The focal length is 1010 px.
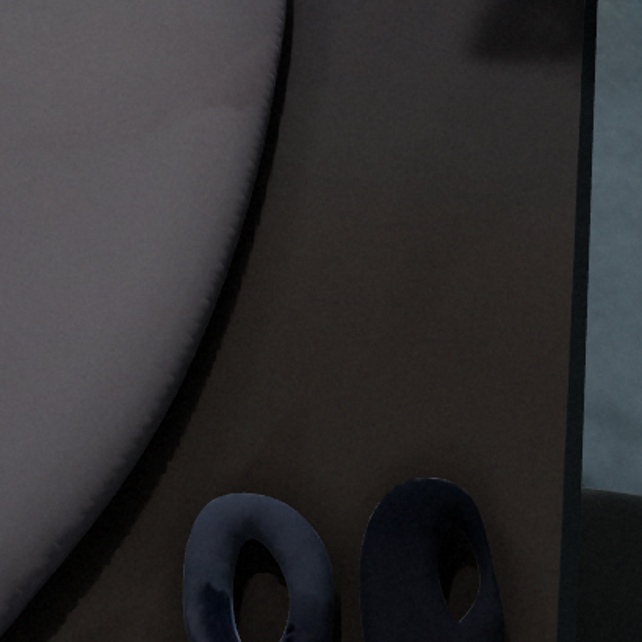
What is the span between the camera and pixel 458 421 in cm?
33.1

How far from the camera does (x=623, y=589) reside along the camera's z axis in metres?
1.043

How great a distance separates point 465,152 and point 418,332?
0.290 ft

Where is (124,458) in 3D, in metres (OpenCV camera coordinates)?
(-0.060, 0.042, 0.310)

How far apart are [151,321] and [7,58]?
0.465 feet

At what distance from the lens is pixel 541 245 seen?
14.65 inches

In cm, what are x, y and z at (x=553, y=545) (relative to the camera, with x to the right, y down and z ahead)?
(7.1, 6.9, 30.6)

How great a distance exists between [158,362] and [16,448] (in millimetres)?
51

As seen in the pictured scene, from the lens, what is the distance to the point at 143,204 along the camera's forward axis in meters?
0.360

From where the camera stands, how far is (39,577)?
0.289 m

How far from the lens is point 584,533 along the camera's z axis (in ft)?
3.542

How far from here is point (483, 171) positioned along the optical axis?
393 mm

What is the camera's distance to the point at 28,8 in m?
0.418

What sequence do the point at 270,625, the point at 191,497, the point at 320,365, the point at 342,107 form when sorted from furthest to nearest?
the point at 342,107 → the point at 320,365 → the point at 191,497 → the point at 270,625

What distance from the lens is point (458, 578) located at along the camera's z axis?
0.300 metres

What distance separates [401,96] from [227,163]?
0.286 ft

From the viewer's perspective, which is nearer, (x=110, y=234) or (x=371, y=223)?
(x=110, y=234)

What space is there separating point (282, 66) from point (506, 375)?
172 millimetres

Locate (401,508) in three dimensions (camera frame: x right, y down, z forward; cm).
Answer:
(2.4, 5.6, 29.7)

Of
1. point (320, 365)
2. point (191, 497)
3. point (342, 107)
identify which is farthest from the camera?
point (342, 107)

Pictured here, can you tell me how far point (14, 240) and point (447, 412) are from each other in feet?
0.522

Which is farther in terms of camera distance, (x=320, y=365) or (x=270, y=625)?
(x=320, y=365)

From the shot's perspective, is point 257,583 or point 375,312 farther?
point 375,312
